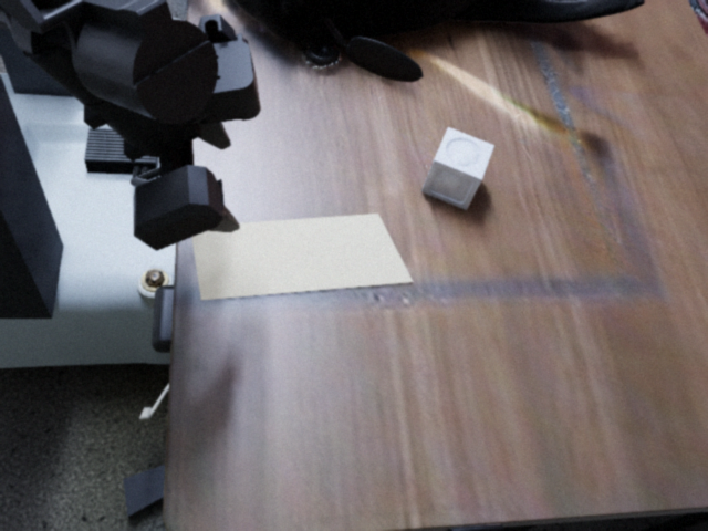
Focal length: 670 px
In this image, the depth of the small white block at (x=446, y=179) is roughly 691 mm.
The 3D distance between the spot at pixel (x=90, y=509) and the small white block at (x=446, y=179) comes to 1016 mm.
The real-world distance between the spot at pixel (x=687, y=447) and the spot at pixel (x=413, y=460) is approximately 261 mm.
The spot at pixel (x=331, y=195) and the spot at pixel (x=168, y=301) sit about 197 mm from each other.
